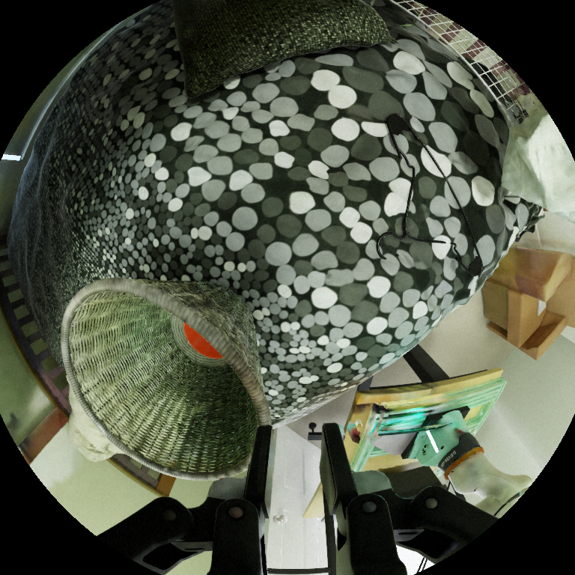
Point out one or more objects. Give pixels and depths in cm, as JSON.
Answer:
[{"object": "wicker basket", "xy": [243, 380], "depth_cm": 16.2}, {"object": "black hanger", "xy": [395, 120], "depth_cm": 29.6}]

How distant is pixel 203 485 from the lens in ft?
2.735

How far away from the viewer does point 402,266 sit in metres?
0.370

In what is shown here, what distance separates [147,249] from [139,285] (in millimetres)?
316

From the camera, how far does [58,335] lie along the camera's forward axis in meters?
0.478

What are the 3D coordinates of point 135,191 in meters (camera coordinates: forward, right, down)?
(0.346, -0.319, -0.203)

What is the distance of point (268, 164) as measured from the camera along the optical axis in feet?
1.148

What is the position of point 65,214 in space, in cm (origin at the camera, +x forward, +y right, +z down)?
(34.3, -61.0, -20.1)

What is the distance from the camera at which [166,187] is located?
0.347 meters

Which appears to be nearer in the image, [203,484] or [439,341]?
[203,484]

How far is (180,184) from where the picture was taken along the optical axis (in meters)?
0.348

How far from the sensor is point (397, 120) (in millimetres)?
296

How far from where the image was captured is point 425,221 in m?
0.355

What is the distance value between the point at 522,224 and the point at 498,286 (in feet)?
2.964

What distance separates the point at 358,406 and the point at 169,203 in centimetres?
64.1

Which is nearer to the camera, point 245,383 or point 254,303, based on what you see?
point 245,383

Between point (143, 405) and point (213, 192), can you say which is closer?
point (143, 405)

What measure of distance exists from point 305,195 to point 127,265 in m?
0.423
